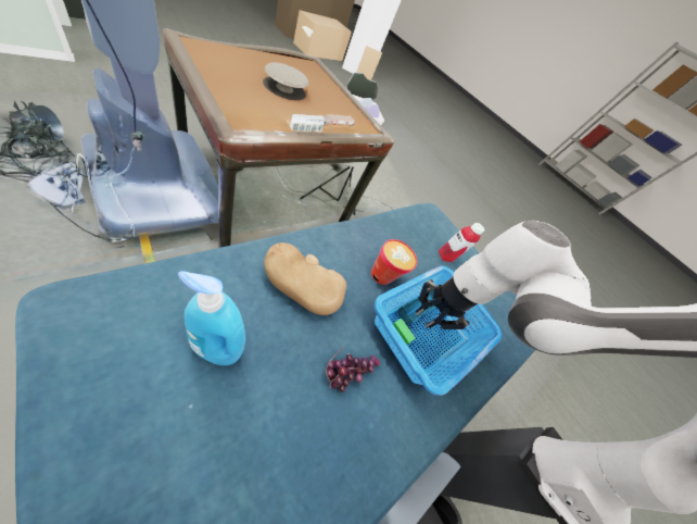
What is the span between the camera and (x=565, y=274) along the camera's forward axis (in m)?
0.462

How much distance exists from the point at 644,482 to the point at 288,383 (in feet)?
2.358

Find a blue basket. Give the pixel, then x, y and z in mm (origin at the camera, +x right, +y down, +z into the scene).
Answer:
[460, 351], at (321, 267, 789)

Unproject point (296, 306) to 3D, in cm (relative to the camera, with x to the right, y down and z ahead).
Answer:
(-14.6, 12.5, 70.0)

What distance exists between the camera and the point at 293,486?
48.9cm

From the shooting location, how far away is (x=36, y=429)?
387mm

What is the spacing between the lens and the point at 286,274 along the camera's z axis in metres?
0.643

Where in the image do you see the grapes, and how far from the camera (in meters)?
[341,364], 0.643 meters

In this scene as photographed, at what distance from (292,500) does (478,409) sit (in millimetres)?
531

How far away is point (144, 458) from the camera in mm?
424

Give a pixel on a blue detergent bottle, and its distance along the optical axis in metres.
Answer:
(222, 339), 0.476 metres

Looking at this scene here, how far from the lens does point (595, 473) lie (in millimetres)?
614

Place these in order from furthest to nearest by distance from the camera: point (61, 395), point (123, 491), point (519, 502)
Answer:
point (519, 502) → point (61, 395) → point (123, 491)

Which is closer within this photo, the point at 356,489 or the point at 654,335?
the point at 654,335

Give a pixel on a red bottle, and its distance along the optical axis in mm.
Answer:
[467,236], 957 mm

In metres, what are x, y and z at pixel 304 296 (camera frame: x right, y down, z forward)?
(-0.115, 0.090, 0.643)

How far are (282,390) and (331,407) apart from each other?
0.119 meters

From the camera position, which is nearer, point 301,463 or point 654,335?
point 654,335

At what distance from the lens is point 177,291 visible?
59.4 cm

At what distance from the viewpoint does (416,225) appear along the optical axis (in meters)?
1.128

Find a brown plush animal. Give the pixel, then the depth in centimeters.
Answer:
[313, 285], 65.3 centimeters

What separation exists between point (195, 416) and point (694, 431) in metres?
0.938
